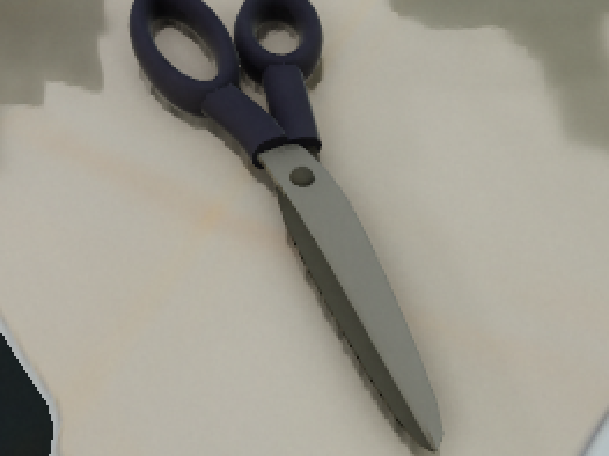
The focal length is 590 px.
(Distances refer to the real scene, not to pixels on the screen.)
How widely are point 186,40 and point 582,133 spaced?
15.5 centimetres

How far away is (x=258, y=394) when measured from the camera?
0.162 m

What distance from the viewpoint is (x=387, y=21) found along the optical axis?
0.833 feet

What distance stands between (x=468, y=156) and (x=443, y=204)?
2.4 cm

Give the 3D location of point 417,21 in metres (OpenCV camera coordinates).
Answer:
(0.045, -0.090, 0.255)

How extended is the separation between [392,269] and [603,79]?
12.3cm

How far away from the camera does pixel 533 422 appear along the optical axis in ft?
0.545

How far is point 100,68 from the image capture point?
8.94 inches

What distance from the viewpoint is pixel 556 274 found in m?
0.191

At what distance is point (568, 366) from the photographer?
175mm

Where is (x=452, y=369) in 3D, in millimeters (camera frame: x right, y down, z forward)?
(37, 37, 172)

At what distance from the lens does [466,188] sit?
20.7cm

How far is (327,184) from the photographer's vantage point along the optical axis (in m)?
0.189

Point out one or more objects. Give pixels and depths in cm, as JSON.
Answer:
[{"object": "purple handled scissors", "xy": [357, 315], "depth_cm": 16.8}]
